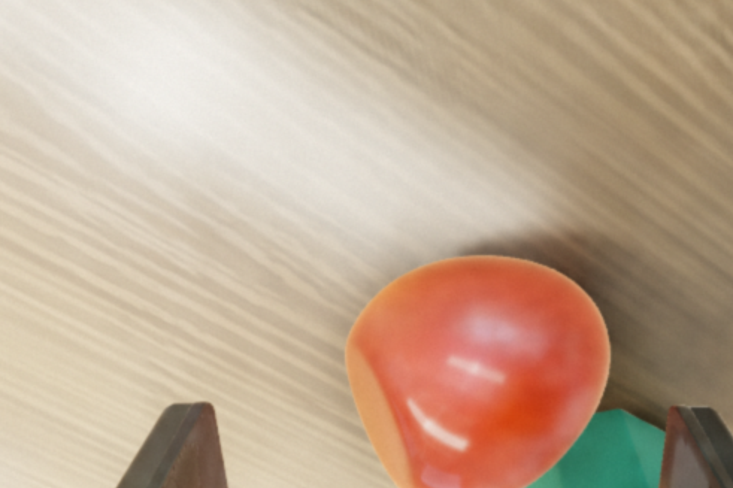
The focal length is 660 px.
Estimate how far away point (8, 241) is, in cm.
12.9
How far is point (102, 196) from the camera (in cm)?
12.5
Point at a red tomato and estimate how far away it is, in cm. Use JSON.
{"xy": [482, 381], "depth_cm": 9.7}
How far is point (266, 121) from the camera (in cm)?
11.9
